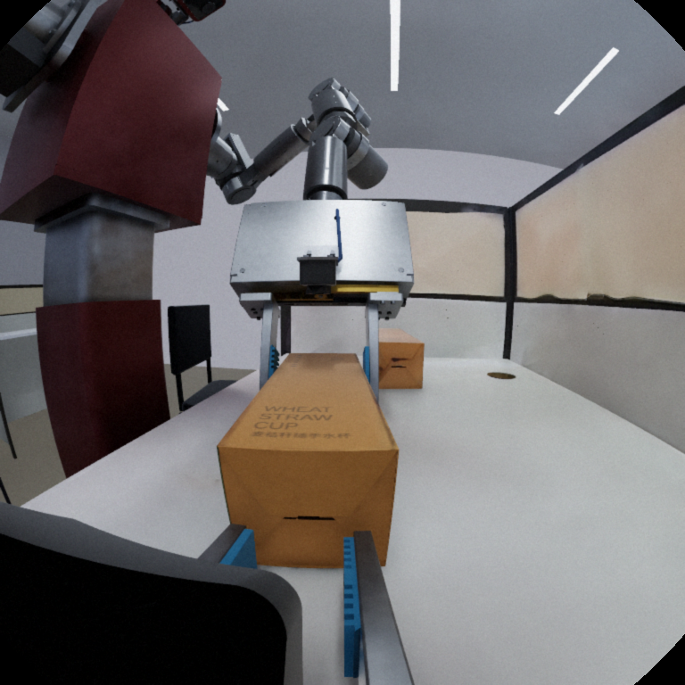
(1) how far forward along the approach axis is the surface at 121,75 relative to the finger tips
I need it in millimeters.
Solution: 40 mm
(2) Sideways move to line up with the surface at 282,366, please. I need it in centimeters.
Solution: 3.3 cm left
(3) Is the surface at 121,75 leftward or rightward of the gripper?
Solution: left
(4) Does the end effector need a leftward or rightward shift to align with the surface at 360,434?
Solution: right
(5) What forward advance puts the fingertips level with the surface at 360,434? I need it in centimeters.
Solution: 2.4 cm
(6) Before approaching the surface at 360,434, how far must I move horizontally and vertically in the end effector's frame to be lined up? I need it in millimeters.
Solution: 22 mm right, then 42 mm up
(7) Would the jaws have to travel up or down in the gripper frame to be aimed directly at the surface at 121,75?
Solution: up
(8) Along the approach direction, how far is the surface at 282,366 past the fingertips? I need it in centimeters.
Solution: 14.7 cm
